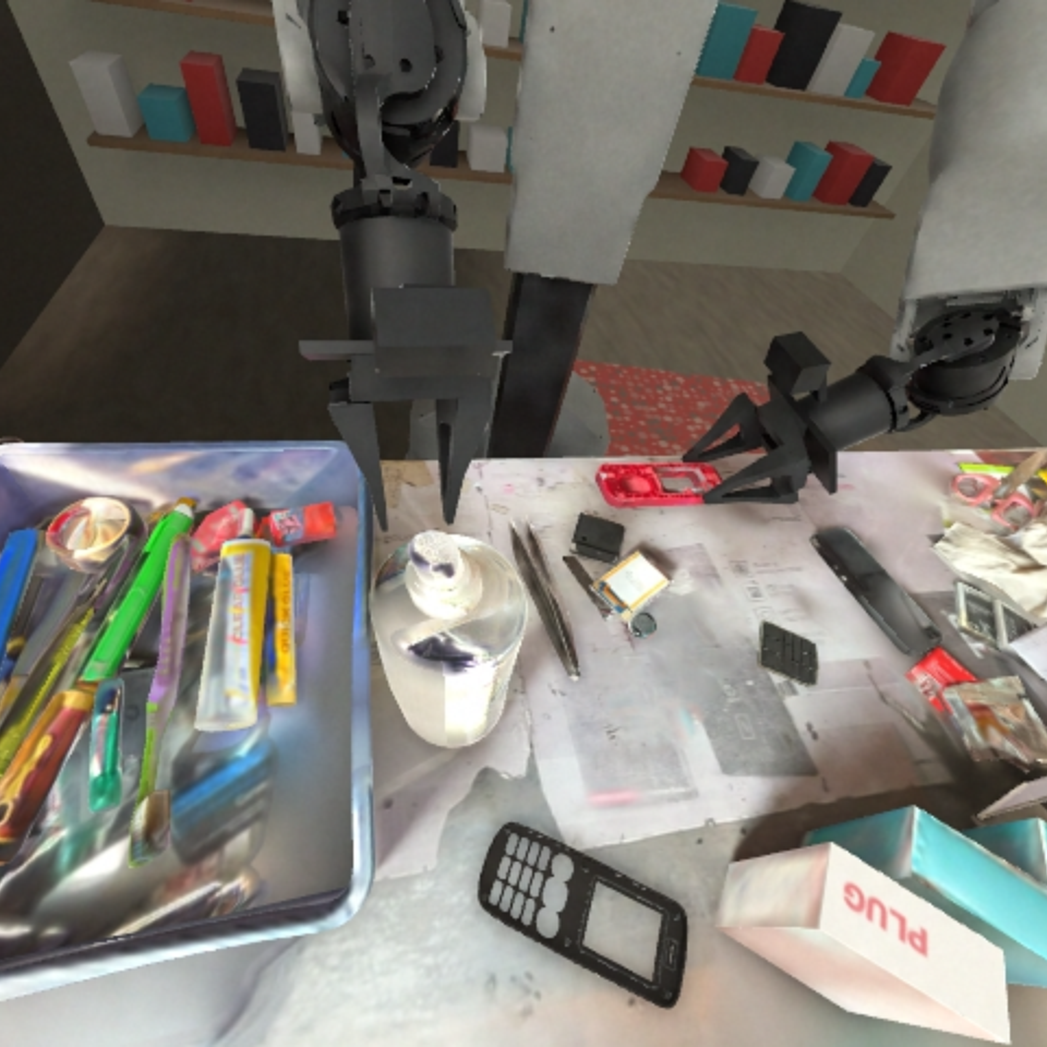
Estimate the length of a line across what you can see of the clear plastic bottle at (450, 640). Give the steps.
Physical size ≈ 6.6 cm
Endpoints: (381, 658), (525, 622)
Size in the image = √((525 − 381)² + (658 − 622)²) = 148 px
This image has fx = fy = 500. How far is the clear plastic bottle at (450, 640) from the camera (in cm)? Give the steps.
Distance = focal length × physical size / size in the image = 500 × 6.6 / 148 = 22.3 cm
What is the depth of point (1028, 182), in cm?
37.7
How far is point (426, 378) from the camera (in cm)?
24.9
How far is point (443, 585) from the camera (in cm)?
19.6
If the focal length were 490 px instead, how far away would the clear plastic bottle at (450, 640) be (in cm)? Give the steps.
Distance = focal length × physical size / size in the image = 490 × 6.6 / 148 = 21.9 cm
